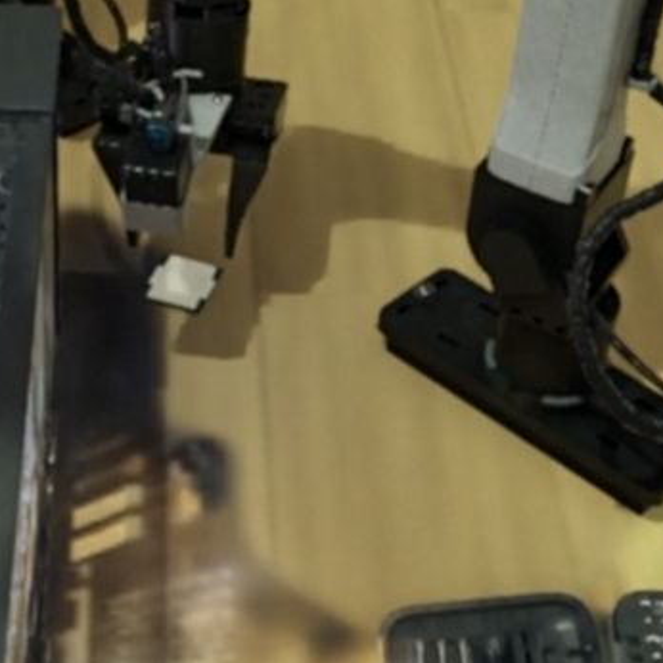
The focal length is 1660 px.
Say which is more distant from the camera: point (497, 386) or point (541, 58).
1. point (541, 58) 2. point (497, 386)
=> 2. point (497, 386)
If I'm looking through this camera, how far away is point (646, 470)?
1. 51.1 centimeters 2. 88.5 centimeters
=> 2. 88.5 centimeters
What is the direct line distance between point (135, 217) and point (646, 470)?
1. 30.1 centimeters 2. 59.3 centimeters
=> 1. 30.1 centimeters
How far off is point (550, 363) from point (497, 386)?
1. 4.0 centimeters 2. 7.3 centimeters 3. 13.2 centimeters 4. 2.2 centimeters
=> 1. 4.0 centimeters
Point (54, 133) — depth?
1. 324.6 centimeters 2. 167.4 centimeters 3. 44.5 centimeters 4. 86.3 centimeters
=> 4. 86.3 centimeters
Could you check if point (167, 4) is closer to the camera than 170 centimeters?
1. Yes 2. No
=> 1. Yes
